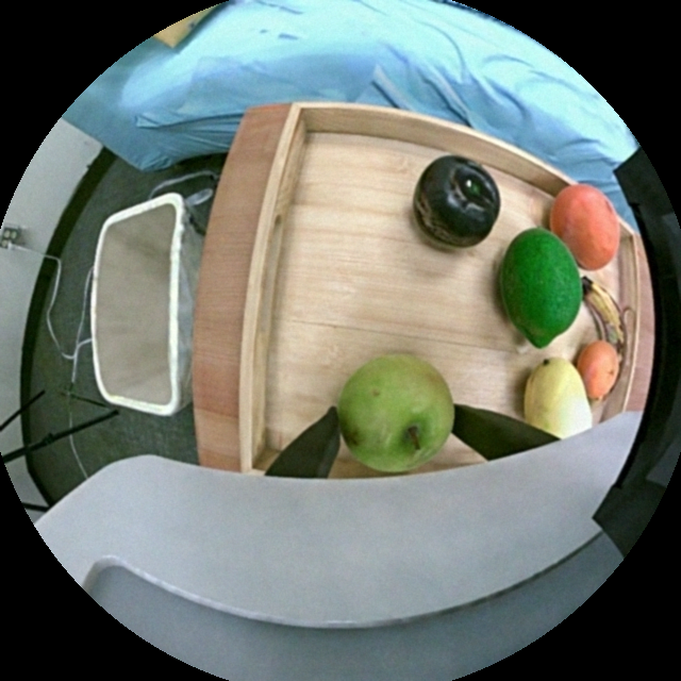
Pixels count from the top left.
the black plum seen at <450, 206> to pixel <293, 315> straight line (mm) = 126
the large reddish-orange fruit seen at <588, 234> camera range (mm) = 109
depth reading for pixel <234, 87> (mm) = 247
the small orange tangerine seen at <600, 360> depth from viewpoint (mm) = 137
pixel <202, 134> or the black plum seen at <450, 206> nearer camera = black plum seen at <450, 206>
